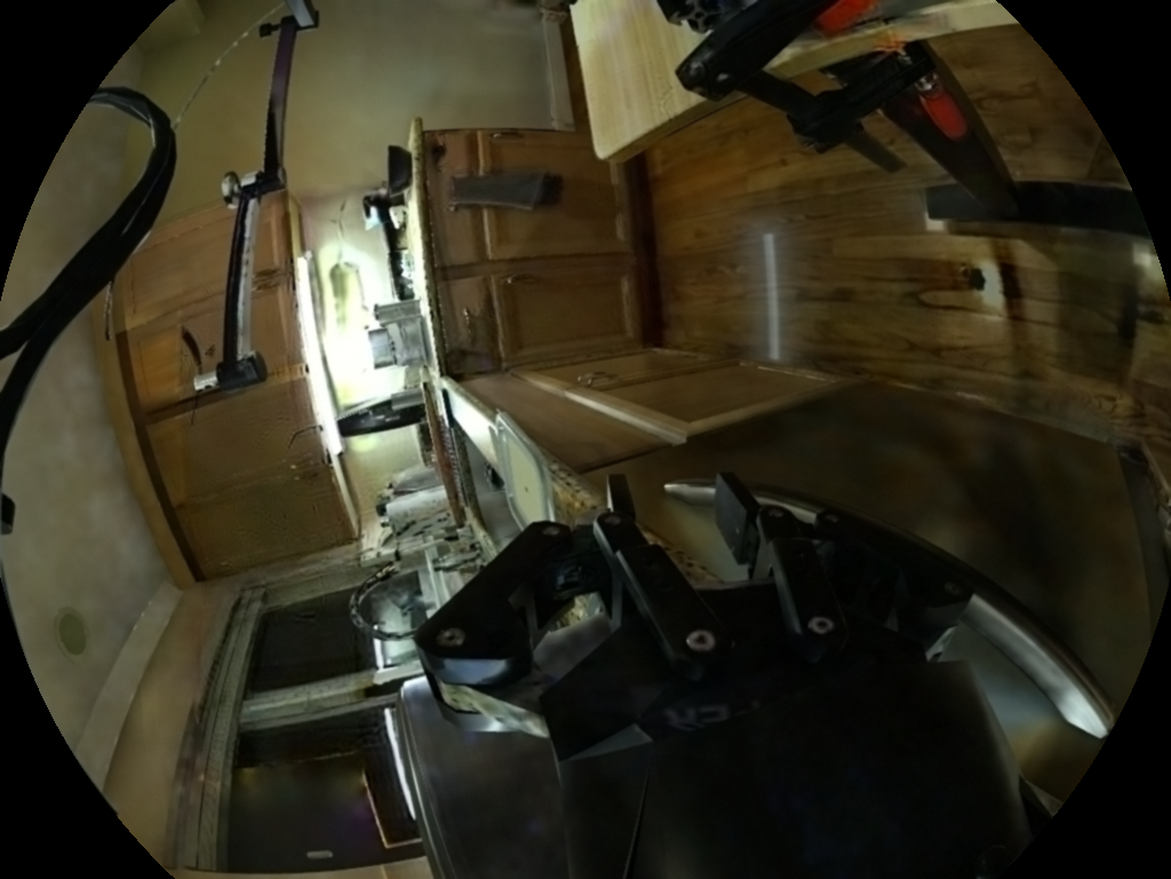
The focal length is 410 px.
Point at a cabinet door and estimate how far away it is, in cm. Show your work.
Position in the image: (587, 301)
Opposite edges: (563, 269), (573, 353)
Size in pixels = sqrt((573 - 563)**2 + (353 - 269)**2) = 85 px
Actual size ~ 30.7 cm
Depth = focal length * actual size / size in pixels = 410 * 30.7 / 85 = 148.1 cm
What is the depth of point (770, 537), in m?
0.11
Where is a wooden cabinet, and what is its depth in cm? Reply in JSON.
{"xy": [457, 247], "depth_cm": 119.2}
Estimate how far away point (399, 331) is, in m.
1.46
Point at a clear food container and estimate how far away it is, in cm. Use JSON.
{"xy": [511, 460], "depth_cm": 56.7}
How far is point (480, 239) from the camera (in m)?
1.23
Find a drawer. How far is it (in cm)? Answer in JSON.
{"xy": [474, 319], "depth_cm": 128.1}
